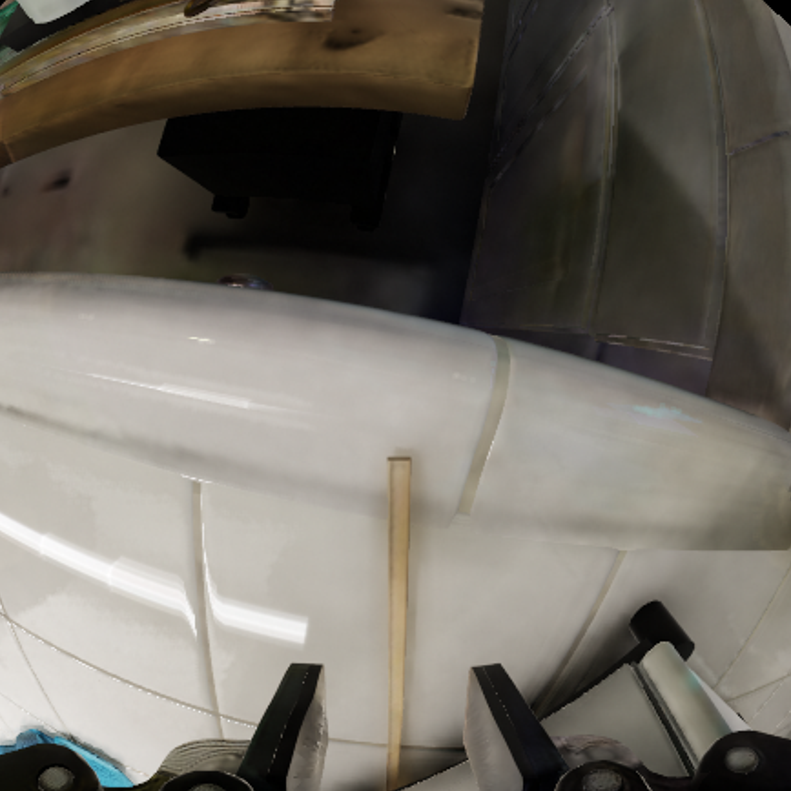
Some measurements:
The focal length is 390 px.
* **gripper lateral delta to the point at (141, 629):** 3.2 in left.
* **vertical error from the tool axis to the thin wooden stick at (401, 544), wrist view:** 1.4 in up.
* **the point at (438, 46) vert. offset from the gripper axis, wrist cam:** 12.4 in up.
* **wrist-cam end effector alignment to the point at (698, 374):** 6.9 in right, then 4.0 in up.
